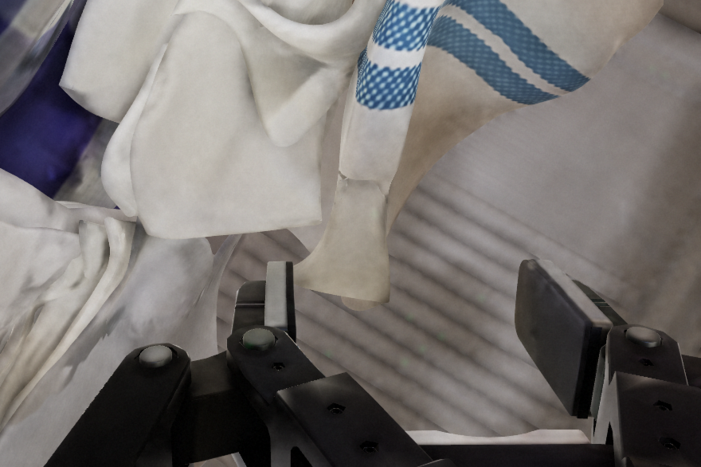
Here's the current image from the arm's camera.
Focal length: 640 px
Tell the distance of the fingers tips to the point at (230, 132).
66 mm

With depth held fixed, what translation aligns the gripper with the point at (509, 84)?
right: 52 mm / up: 45 mm

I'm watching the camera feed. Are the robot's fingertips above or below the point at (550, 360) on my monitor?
above

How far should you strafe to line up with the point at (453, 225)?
right: 54 mm

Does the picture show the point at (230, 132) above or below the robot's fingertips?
above

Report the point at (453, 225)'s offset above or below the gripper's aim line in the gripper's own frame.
down: 29 mm

